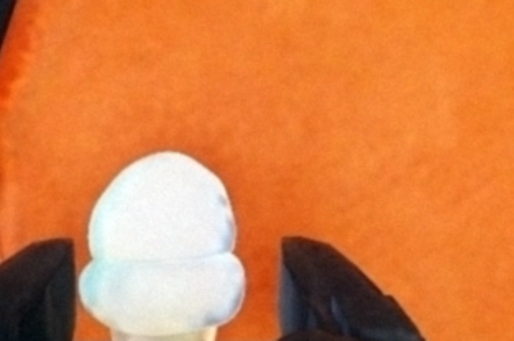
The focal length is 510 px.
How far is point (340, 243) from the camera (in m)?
0.154
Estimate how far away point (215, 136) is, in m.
0.147
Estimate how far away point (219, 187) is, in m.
0.127
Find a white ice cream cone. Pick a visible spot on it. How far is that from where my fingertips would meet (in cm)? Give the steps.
Where the fingertips would meet: pixel (177, 276), depth ≈ 13.6 cm
White ice cream cone: pixel (142, 272), depth ≈ 11.5 cm
Forward = object depth - fingertip depth = 11.5 - 13.6 = -2.1 cm
Right of the fingertips ≈ -0.7 cm
Down from the fingertips ≈ -0.6 cm
Total distance = sqrt(forward^2 + right^2 + down^2) = sqrt((-2.1)^2 + (-0.7)^2 + (-0.6)^2) = 2.3 cm
